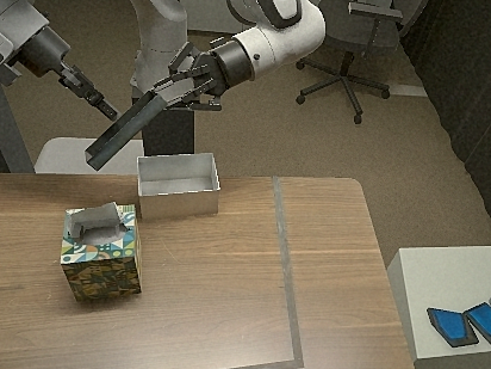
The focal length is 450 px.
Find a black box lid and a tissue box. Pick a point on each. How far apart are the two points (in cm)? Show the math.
Black box lid: pixel (131, 122), depth ≈ 72.9 cm
Tissue box: pixel (113, 262), depth ≈ 73.8 cm
Difference across the image ≈ 23.2 cm
Depth difference = 73.8 - 72.9 = 0.9 cm
Straight-line distance = √(difference across the image² + depth difference²) = √(23.2² + 0.9²) = 23.2 cm
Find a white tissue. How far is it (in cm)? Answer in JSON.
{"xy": [94, 215], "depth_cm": 73.6}
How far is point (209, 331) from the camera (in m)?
0.811
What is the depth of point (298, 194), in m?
1.066
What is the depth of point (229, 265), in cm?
90.6
